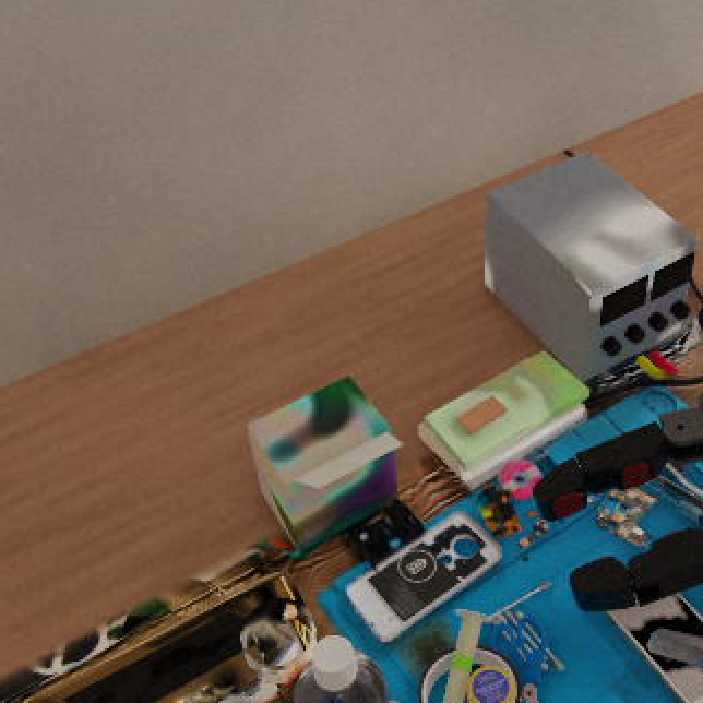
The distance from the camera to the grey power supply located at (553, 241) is 48.6in.
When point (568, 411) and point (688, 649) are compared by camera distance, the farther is point (568, 411).
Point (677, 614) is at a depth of 42.0in.
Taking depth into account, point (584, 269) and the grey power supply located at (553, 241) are 2.2in apart.
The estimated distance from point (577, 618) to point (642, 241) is 16.5in.
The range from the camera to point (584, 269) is 47.2in.
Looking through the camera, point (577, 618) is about 42.7in away.
